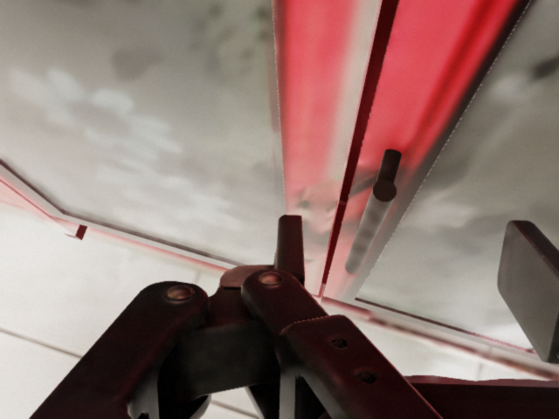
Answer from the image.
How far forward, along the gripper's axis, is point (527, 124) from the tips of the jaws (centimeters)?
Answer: Around 6.3 cm.
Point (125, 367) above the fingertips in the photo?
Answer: Nope.
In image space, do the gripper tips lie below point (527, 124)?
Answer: Yep.
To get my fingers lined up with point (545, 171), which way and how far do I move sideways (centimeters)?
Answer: Right by 7.5 cm.
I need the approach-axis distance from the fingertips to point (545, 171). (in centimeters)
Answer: Around 8.5 cm.
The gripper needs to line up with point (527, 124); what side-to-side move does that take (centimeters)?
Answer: Right by 5.6 cm.
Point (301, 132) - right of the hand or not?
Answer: Nope.
